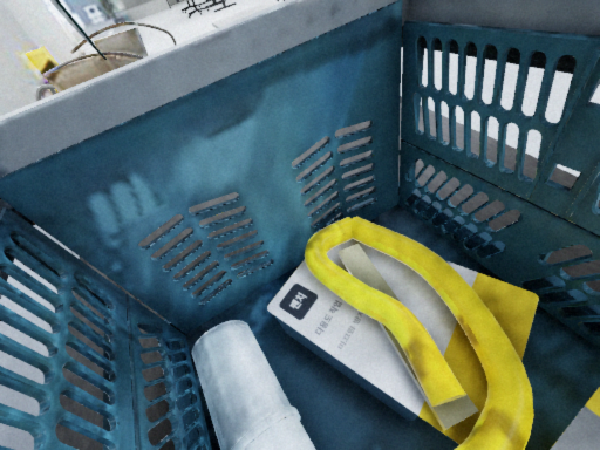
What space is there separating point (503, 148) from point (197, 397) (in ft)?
0.640

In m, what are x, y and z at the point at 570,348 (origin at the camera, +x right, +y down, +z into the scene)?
(0.128, 0.059, 0.132)

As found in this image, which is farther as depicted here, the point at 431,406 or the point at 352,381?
the point at 352,381

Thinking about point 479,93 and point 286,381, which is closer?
point 479,93

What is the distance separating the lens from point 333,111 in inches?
5.47

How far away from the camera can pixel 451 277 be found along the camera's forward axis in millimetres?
123

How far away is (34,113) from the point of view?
0.287ft

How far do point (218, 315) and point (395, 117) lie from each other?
0.169 m

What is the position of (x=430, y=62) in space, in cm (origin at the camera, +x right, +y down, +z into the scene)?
(6.1, -7.5, 12.9)

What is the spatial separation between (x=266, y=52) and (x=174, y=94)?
0.039m

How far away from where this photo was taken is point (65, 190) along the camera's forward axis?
103 millimetres

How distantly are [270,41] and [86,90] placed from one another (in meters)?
0.066

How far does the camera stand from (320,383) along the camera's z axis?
147 millimetres

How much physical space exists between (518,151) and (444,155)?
0.038 meters

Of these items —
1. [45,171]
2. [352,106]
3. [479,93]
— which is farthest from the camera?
[352,106]

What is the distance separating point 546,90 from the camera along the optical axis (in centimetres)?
9.6

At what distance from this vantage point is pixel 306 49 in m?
0.116

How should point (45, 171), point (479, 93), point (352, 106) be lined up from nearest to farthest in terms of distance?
point (45, 171) → point (479, 93) → point (352, 106)

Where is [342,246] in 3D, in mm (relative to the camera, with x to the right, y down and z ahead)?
(25, 13, 164)

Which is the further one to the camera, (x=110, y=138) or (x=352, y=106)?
(x=352, y=106)

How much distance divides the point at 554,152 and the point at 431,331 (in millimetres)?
84

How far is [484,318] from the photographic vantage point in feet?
0.357

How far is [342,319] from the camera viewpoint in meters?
0.135
